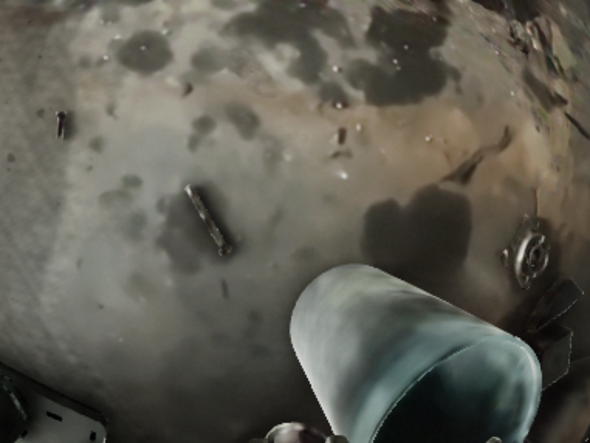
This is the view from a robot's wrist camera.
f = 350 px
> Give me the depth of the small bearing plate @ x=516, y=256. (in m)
0.284
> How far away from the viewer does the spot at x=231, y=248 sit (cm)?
23.6
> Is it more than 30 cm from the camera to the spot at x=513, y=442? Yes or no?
no
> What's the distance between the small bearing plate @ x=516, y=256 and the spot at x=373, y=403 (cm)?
24.9
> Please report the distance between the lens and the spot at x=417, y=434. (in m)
0.114
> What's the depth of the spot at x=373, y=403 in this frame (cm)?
11.4
